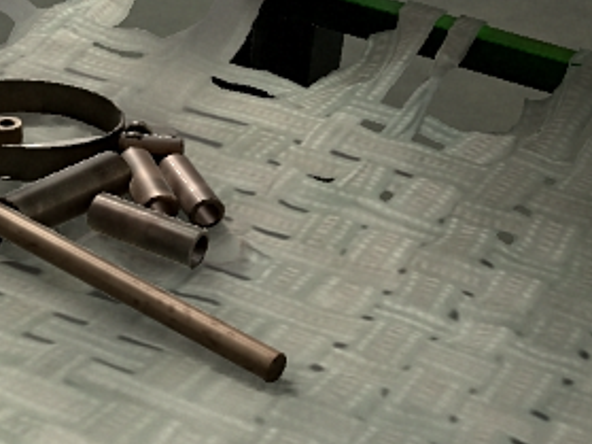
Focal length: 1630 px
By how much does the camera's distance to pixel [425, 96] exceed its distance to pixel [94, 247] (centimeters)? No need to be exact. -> 20 centimeters
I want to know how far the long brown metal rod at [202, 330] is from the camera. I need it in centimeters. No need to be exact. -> 99 centimeters
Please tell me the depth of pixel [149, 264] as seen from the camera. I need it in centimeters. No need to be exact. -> 110 centimeters
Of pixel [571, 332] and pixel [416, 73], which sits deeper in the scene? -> Pixel [416, 73]
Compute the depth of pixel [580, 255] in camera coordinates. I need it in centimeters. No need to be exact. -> 114 centimeters
